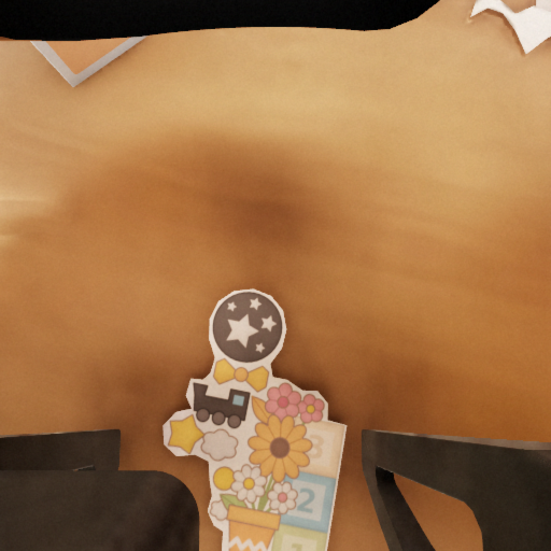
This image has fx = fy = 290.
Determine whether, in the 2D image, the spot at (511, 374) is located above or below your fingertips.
Above
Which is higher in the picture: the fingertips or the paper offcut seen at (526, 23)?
The paper offcut seen at (526, 23)
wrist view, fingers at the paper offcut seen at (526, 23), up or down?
Up
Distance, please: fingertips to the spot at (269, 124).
14 centimeters
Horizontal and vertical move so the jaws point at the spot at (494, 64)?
Right: 12 centimeters; up: 17 centimeters
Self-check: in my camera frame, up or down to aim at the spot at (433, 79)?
Up
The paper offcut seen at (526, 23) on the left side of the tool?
Nope
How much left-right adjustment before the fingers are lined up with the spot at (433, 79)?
Right: 9 centimeters
